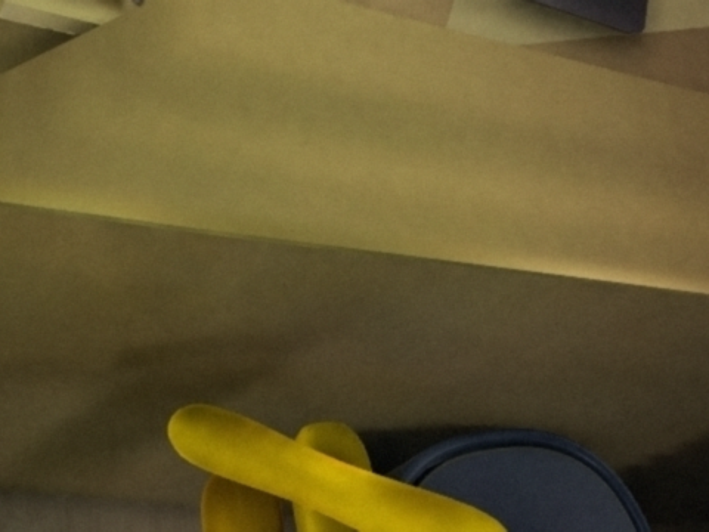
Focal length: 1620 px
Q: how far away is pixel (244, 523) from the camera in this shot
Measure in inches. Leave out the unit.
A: 20
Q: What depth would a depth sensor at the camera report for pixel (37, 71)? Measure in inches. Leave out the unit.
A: 15
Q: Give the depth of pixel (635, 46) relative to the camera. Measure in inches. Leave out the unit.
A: 19
